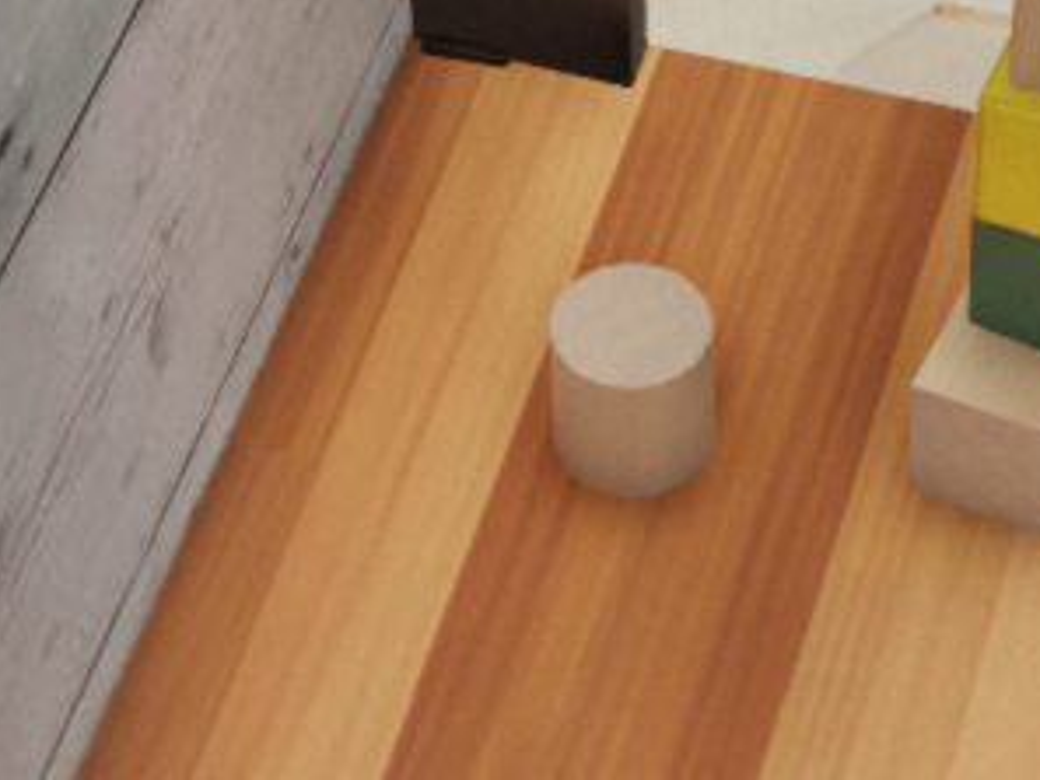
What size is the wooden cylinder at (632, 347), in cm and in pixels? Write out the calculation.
Physical span ~ 4.1 cm
Endpoints: (632, 262), (632, 496)
Apparent span = 496 - 262 = 234 px
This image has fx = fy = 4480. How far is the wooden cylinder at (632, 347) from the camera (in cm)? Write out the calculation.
Distance = focal length * physical span / apparent span = 4480 * 4.1 / 234 = 78.5 cm
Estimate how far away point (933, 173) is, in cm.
83.0
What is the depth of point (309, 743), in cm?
74.4
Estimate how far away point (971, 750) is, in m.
0.739
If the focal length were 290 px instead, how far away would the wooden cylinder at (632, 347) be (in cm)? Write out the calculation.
Distance = focal length * physical span / apparent span = 290 * 4.1 / 234 = 5.1 cm
